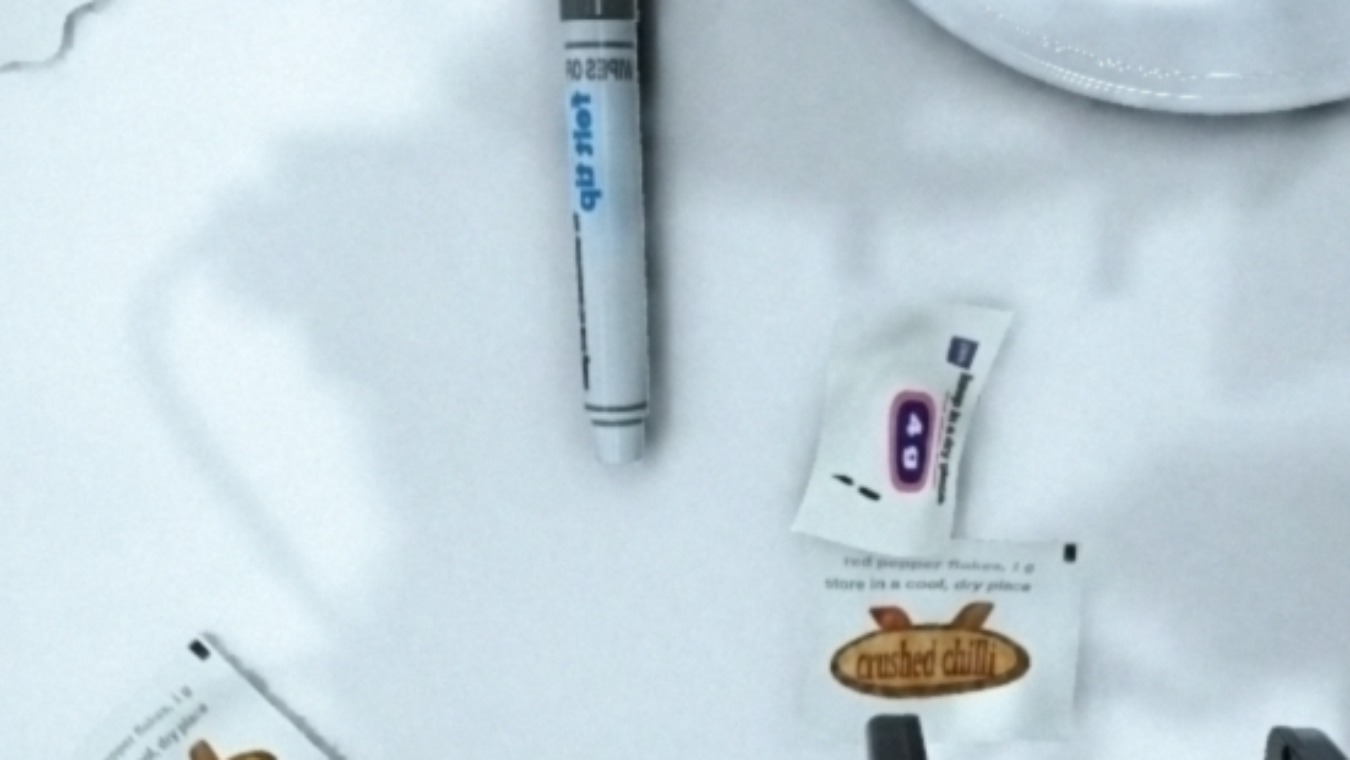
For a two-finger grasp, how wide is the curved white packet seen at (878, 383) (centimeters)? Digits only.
2.9
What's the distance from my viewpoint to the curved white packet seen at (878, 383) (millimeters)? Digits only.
277
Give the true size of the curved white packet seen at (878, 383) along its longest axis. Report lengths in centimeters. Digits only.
5.2
